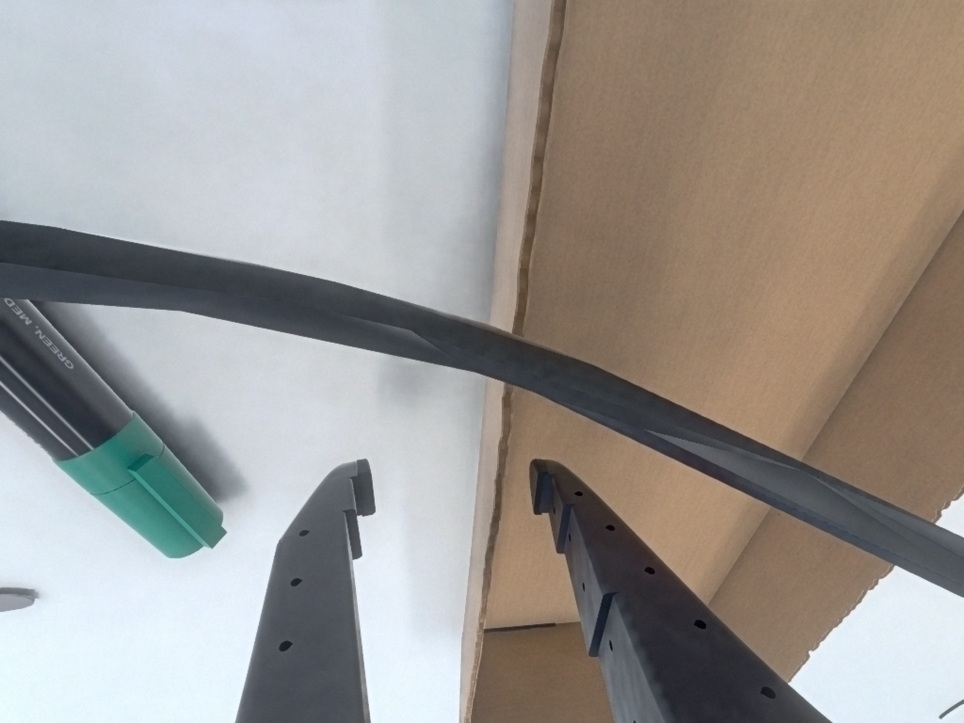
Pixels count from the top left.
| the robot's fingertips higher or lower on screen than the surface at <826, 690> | higher |
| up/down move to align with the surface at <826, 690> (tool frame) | down by 274 mm |
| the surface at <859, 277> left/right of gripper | right |
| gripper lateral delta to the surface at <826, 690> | right by 246 mm |
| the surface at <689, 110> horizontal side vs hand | right |
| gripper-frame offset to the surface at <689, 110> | right by 44 mm, up by 75 mm, forward by 18 mm |
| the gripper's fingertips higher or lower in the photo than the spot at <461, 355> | lower |
